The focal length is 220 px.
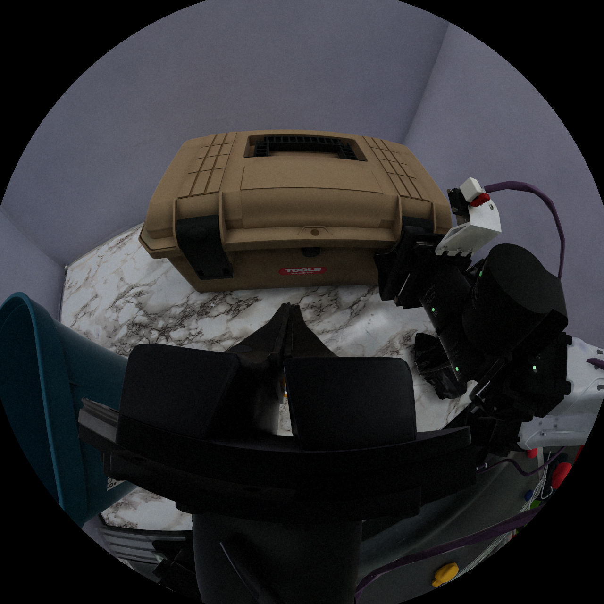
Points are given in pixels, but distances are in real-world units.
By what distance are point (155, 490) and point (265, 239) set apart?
0.231 metres

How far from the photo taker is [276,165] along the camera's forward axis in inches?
8.83

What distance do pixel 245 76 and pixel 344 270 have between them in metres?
0.451

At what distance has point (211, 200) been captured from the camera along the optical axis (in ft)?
0.670

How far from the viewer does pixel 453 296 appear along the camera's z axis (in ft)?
0.545

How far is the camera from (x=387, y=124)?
0.467m

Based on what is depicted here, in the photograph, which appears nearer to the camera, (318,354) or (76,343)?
(318,354)

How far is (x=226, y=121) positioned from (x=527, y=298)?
559 millimetres

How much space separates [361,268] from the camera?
0.348m

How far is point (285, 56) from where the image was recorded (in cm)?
23.7

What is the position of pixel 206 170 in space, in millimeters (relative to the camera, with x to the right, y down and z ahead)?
(-117, -162, 216)

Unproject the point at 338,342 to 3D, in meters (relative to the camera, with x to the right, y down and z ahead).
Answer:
(0.063, 0.071, 0.371)

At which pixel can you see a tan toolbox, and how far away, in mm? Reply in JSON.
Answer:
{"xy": [339, 218], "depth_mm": 231}

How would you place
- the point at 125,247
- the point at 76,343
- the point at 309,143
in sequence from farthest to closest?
1. the point at 125,247
2. the point at 309,143
3. the point at 76,343

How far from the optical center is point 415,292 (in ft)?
0.708

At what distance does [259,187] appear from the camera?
20.6cm

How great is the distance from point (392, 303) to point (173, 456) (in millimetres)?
438

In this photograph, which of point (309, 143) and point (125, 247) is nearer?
point (309, 143)
